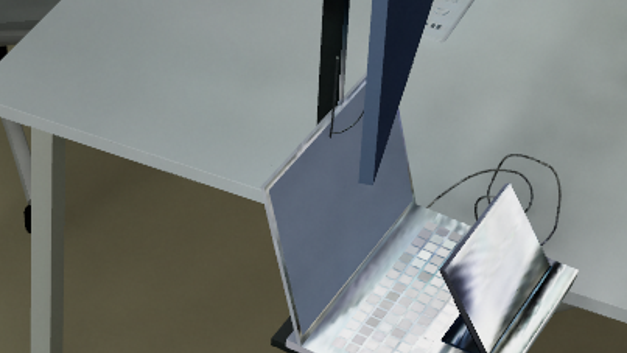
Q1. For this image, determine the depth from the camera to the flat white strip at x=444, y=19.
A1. 3.1 m

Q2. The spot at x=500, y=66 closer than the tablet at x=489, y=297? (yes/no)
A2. no

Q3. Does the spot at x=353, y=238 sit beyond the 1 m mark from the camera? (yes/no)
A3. yes

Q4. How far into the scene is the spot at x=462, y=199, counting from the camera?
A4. 2.7 m

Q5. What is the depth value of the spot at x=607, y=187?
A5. 2.7 m

